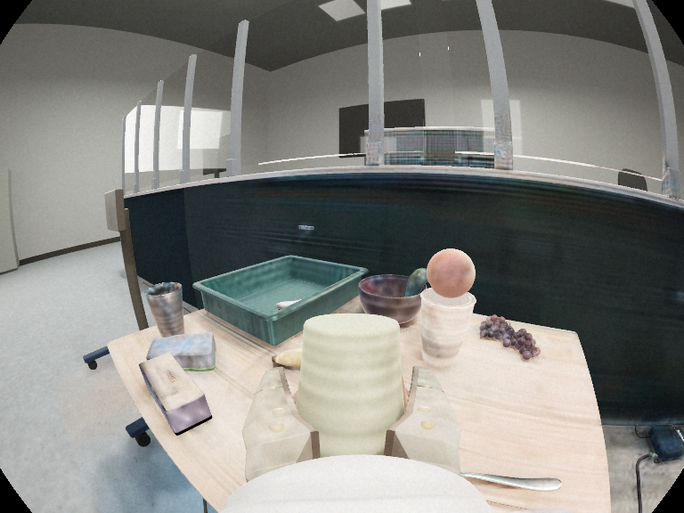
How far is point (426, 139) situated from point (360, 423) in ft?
2.83

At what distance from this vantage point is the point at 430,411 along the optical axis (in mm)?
113

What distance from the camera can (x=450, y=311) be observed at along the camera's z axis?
0.36 m

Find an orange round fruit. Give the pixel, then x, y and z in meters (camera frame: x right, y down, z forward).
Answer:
(451, 266), at (0.146, 0.014, 0.353)

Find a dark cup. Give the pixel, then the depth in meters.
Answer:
(168, 317), 0.426 meters

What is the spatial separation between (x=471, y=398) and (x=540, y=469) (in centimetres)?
14.6

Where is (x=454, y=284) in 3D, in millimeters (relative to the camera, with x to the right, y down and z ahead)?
(151, 38, 351)

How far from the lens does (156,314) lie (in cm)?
41.7

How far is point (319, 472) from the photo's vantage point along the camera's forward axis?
6.4 cm

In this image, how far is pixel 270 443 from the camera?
95mm

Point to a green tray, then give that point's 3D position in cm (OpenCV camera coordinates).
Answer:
(261,281), at (-21.9, 6.9, 73.1)

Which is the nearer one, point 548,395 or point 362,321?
point 362,321

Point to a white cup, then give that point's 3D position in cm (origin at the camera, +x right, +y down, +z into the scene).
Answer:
(439,352), at (14.7, 14.4, 38.3)

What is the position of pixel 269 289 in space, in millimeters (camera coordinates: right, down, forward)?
(-196, 90, 727)

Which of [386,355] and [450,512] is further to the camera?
[386,355]

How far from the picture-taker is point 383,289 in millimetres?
625

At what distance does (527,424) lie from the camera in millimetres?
249

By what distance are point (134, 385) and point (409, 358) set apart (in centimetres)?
44.6

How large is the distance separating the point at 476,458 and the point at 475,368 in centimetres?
18.1

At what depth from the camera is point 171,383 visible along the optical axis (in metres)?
0.28

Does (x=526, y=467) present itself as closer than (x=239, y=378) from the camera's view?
Yes
